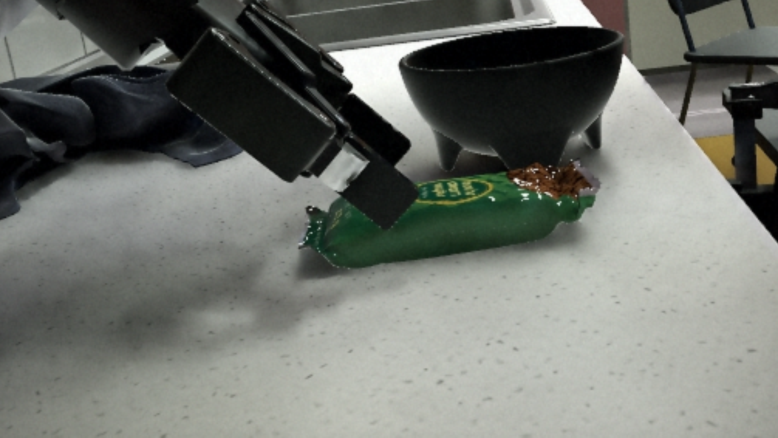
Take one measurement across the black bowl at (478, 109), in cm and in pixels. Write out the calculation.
Actual size ≈ 10.2 cm
Edges: (416, 107), (612, 92)
Apparent size = √((612 - 416)² + (107 - 92)²) = 197 px
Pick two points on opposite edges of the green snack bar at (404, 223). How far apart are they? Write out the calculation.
Actual size ≈ 12.9 cm
Edges: (298, 241), (596, 192)
Apparent size = √((596 - 298)² + (241 - 192)²) = 302 px
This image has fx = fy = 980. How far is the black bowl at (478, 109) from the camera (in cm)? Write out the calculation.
Distance from the camera = focal length × actual size / apparent size = 980 × 10.2 / 197 = 50.7 cm
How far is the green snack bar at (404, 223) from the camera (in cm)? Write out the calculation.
Distance from the camera = focal length × actual size / apparent size = 980 × 12.9 / 302 = 41.9 cm
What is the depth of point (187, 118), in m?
0.704
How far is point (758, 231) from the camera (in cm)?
39.8
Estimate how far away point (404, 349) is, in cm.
34.1
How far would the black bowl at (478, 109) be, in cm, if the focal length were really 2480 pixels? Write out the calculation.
Distance from the camera = focal length × actual size / apparent size = 2480 × 10.2 / 197 = 128.4 cm
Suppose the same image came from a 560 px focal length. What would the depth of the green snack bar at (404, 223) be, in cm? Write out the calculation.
Distance from the camera = focal length × actual size / apparent size = 560 × 12.9 / 302 = 23.9 cm
